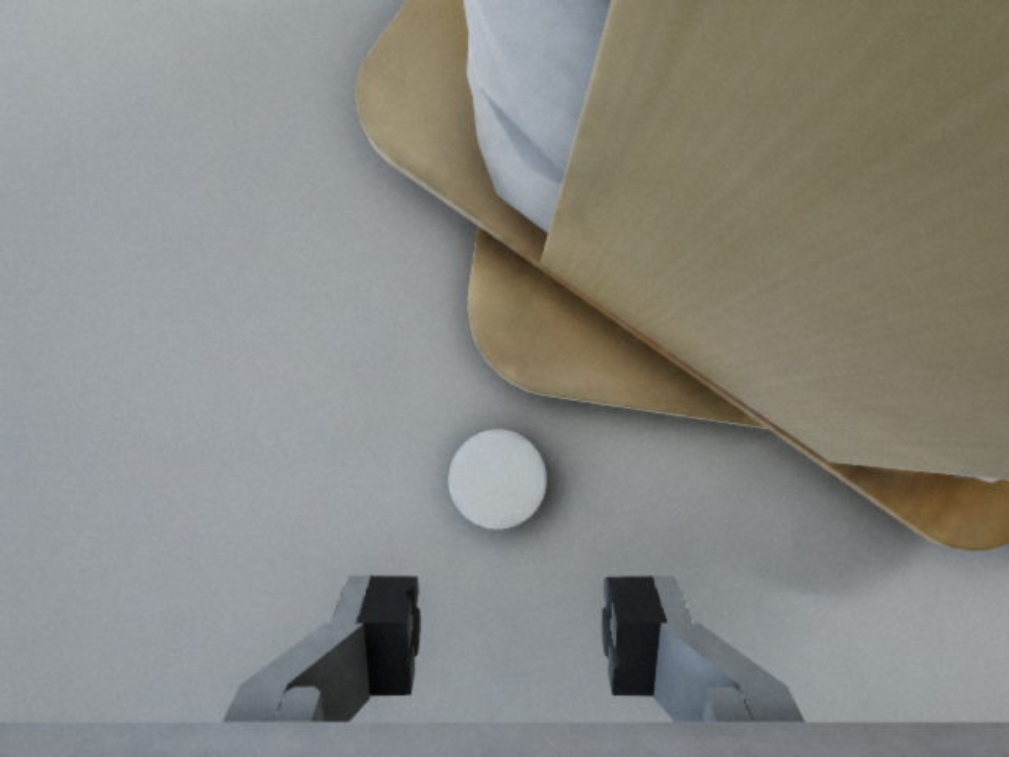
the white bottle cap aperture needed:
2.8 centimeters
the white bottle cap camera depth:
20.1 centimeters
